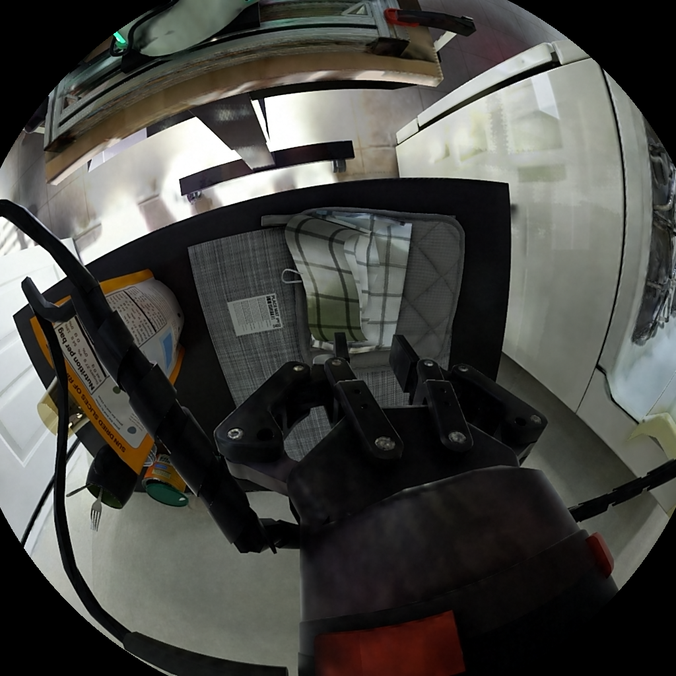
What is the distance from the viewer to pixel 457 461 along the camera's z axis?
2.86 inches

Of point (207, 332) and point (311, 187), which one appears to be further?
point (207, 332)

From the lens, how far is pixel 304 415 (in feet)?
0.40

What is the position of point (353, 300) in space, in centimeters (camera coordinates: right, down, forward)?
(1.8, -4.2, 29.4)

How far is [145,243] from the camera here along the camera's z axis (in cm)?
24.2

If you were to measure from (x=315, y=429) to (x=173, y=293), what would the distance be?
28.8 cm

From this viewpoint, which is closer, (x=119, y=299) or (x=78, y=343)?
(x=78, y=343)

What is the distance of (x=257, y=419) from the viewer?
84mm

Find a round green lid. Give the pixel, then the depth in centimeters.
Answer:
(157, 489), 33.3 centimeters

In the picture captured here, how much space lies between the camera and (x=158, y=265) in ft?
0.84

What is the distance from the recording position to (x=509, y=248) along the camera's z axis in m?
0.32

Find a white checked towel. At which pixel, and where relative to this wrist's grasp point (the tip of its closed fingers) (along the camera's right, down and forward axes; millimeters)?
(349,280), offset (-7, -69, 109)

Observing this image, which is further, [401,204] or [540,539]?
[401,204]

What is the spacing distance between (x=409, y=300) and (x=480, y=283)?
12.1 cm

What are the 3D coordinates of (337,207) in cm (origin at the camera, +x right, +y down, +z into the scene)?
(0.0, -14.0, 25.6)

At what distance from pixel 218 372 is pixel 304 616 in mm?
337

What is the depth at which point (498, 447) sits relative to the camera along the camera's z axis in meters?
0.08

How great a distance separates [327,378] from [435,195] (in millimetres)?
277

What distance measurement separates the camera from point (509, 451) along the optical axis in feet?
0.25
